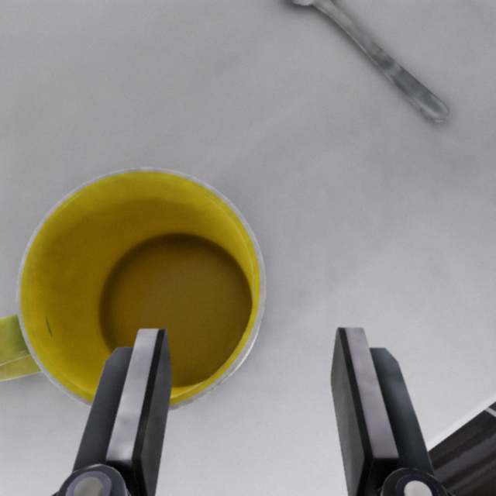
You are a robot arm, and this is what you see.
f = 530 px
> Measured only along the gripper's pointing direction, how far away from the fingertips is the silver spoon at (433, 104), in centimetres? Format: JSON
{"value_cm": 18.2}
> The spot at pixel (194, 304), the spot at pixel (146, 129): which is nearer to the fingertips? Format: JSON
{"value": "spot at pixel (194, 304)"}
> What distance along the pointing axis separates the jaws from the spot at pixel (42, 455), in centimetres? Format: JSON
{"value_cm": 5.2}
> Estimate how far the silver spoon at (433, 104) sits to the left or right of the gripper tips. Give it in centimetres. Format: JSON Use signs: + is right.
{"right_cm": 9.9}
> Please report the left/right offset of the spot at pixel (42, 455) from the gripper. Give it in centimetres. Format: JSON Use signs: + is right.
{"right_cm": -9.9}
